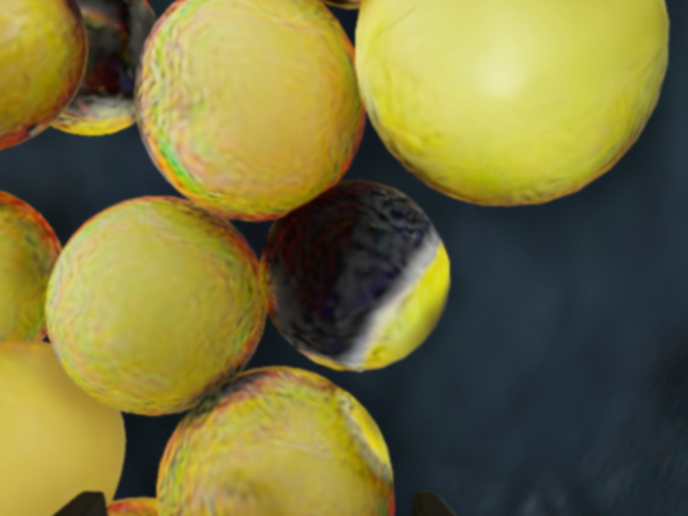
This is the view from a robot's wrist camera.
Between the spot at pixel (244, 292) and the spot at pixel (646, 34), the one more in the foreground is the spot at pixel (646, 34).
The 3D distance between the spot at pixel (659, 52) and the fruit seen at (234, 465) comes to 7.0 centimetres.
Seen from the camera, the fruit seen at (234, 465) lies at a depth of 9.9 centimetres.
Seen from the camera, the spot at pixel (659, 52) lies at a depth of 8.5 centimetres.
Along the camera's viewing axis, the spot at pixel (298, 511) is 9.7 centimetres out.
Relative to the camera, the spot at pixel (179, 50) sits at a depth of 9.8 centimetres.
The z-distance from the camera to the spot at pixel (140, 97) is 10.4 centimetres.
